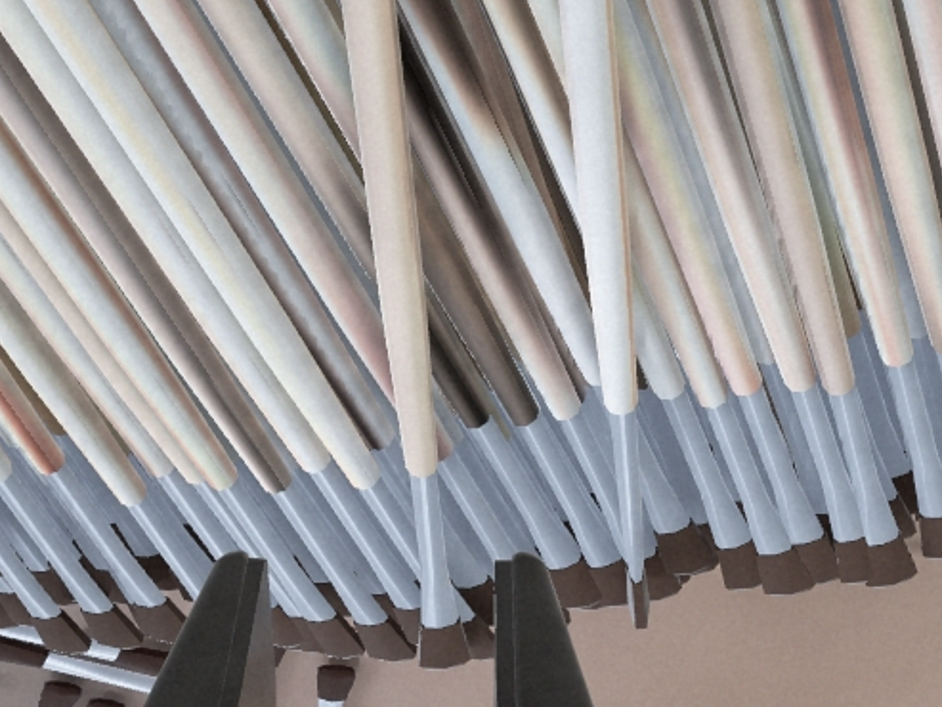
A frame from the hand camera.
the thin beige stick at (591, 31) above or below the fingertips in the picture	above
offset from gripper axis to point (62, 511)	5 centimeters to the left, 6 centimeters down
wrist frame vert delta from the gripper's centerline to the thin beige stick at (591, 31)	2 centimeters up
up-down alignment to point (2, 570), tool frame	6 centimeters down
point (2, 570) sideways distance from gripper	5 centimeters to the left
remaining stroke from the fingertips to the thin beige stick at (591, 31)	5 centimeters
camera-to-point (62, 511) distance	22 centimeters
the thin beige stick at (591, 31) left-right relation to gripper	right
